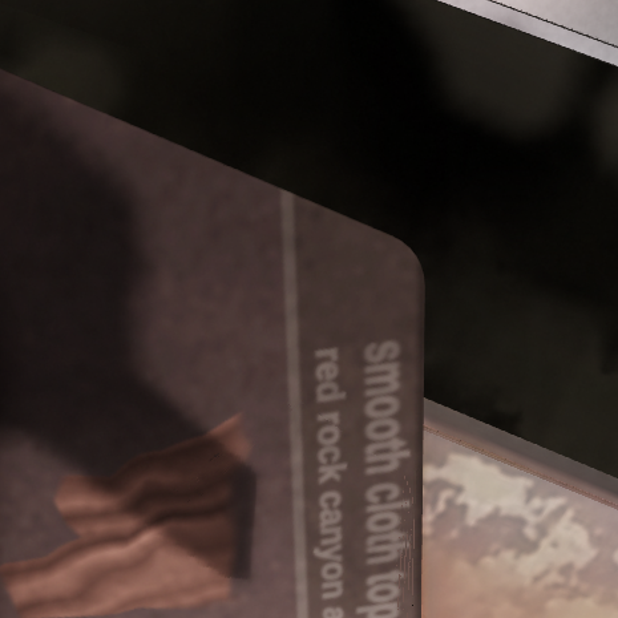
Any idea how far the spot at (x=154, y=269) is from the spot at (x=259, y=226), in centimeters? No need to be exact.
2
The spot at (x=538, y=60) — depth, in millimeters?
981
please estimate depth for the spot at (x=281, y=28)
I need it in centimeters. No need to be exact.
94
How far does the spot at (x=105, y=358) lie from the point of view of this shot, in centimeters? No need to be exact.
21
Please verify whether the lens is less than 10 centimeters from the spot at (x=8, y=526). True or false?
False
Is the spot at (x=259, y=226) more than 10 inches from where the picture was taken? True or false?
False
